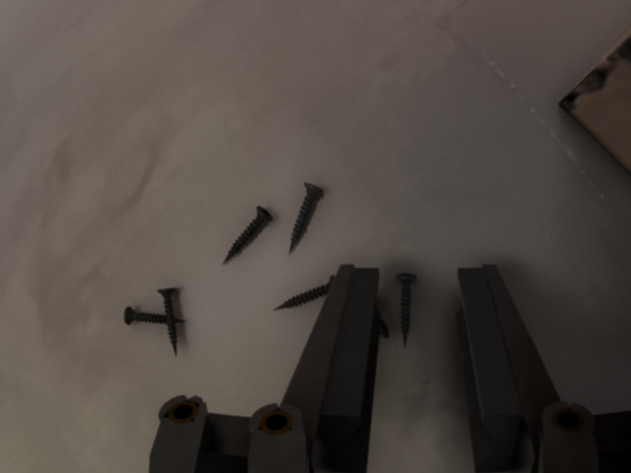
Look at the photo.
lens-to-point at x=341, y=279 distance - 13.4 centimeters
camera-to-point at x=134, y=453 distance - 18.6 centimeters
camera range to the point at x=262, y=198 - 17.4 centimeters
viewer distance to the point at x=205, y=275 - 17.9 centimeters
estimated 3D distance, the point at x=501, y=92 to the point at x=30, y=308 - 22.7 centimeters
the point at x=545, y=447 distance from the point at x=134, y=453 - 18.1 centimeters
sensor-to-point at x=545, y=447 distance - 6.4 centimeters
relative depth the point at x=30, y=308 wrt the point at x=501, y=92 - 4.1 centimeters
